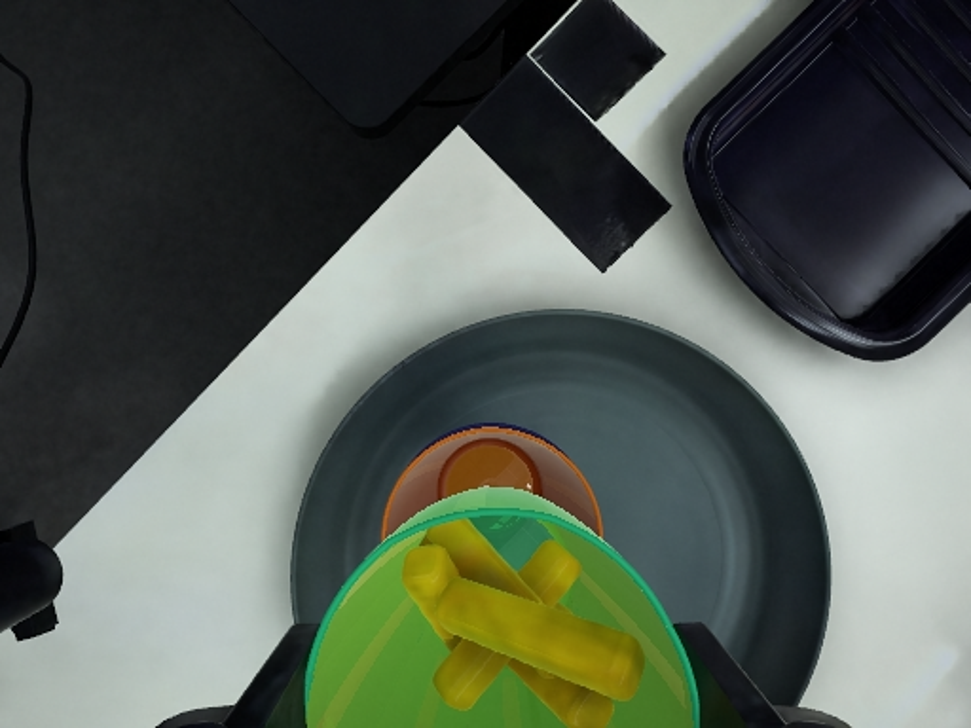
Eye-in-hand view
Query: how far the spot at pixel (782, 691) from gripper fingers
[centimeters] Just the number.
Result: 23.0
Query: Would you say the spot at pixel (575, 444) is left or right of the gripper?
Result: right
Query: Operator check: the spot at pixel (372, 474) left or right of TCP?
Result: left
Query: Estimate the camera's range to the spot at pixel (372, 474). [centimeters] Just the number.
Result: 31.2
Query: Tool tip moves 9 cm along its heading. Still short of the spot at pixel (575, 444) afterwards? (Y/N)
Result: Y
